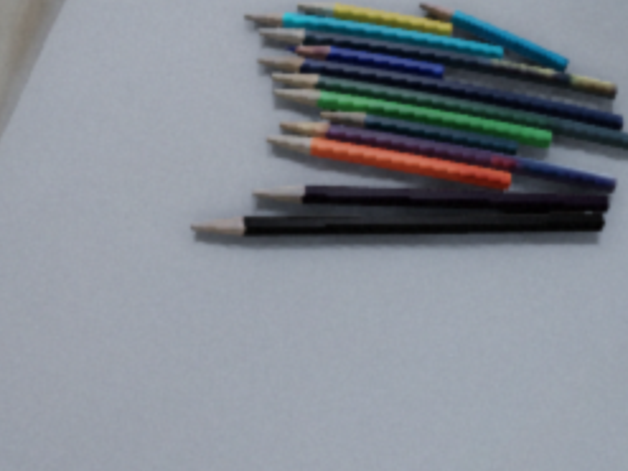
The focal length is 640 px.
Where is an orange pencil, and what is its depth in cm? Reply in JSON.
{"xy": [390, 156], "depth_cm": 25.1}
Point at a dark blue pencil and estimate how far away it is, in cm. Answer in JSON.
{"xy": [385, 77], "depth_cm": 26.7}
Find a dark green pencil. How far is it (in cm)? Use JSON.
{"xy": [390, 95], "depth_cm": 26.3}
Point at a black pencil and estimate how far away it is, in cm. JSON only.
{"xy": [369, 225], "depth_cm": 23.9}
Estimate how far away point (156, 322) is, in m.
0.235
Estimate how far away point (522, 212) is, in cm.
24.7
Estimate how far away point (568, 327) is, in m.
0.227
